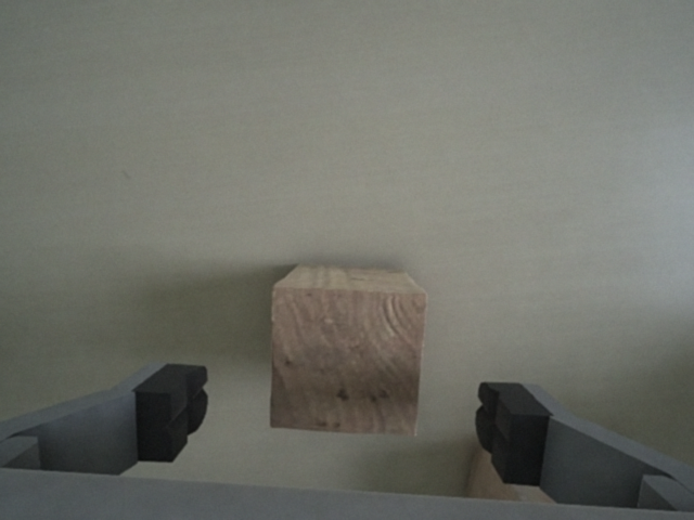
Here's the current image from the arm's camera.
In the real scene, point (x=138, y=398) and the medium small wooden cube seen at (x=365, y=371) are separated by six centimetres, point to point.
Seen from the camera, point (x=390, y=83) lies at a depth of thirteen centimetres.
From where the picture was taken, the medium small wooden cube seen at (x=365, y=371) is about ten centimetres away.
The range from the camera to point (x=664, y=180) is fourteen centimetres.
